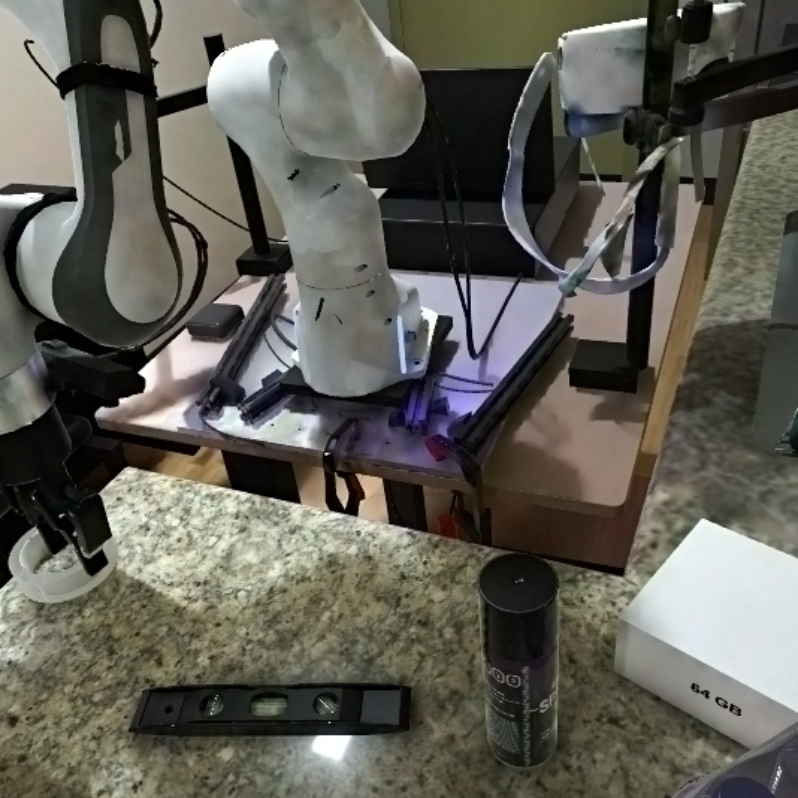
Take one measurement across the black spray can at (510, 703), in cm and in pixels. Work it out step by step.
True size ≈ 4.9 cm
Edges: (485, 704), (557, 703)
Size in the image = sqrt((557 - 485)^2 + (704 - 703)^2) = 72 px
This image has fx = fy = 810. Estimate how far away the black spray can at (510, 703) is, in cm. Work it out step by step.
Distance from the camera = focal length * true size / size in the image = 810 * 4.9 / 72 = 55.1 cm
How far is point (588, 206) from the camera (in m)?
1.475
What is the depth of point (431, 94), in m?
1.238
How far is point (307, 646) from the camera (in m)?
0.710
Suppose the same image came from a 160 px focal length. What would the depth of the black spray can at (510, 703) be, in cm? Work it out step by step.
Distance from the camera = focal length * true size / size in the image = 160 * 4.9 / 72 = 10.9 cm
